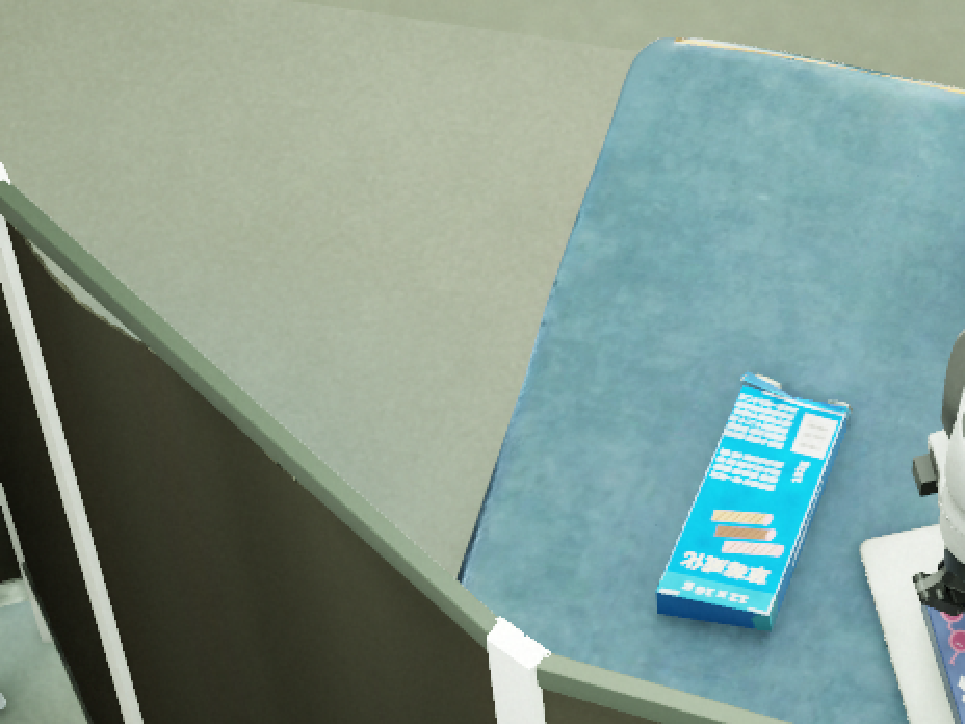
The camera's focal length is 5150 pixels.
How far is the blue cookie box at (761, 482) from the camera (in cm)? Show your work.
Actual size ≈ 22.0 cm
Edge pixels: (710, 621), (793, 397)
Size in the image = √((793 − 710)² + (621 − 397)²) = 239 px
Depth = focal length × actual size / size in the image = 5150 × 22.0 / 239 = 474.1 cm
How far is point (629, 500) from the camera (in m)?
4.565
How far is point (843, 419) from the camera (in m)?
4.549
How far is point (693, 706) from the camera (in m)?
3.340
